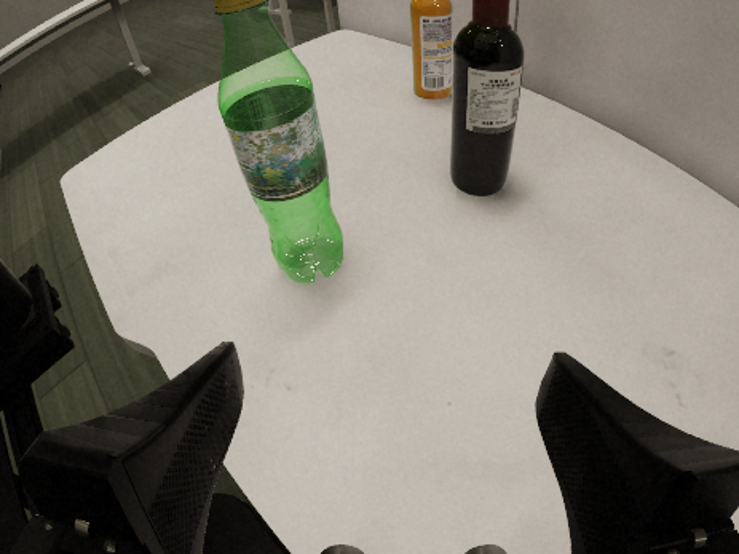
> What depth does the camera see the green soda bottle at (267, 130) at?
24.2 centimetres.
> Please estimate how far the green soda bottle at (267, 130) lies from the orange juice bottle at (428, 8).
33.1 centimetres.
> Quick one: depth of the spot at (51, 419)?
109.4 centimetres.
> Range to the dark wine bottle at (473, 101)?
33.4 centimetres.
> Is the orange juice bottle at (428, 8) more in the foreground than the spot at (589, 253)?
No.
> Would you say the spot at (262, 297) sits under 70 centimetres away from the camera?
Yes.
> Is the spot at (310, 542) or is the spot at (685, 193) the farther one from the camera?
The spot at (685, 193).
